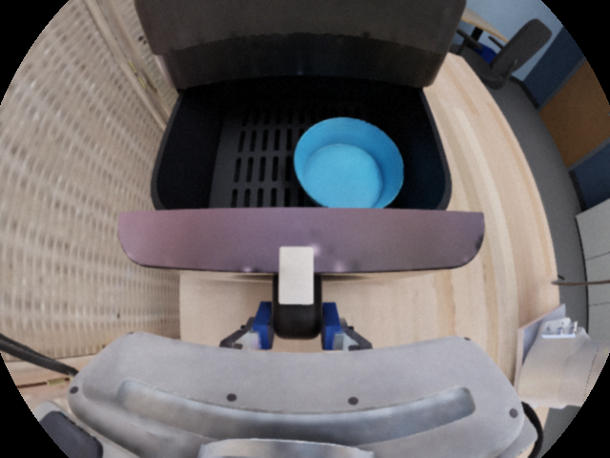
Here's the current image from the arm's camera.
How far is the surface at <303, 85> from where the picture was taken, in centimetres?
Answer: About 27.5 centimetres
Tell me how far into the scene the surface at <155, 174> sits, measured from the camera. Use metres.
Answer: About 0.168 metres
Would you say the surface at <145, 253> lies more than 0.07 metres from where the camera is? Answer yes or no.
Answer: Yes
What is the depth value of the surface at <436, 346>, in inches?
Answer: About 3.5 inches
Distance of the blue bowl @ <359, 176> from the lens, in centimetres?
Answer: About 26.3 centimetres
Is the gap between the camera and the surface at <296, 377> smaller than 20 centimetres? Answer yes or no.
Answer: Yes
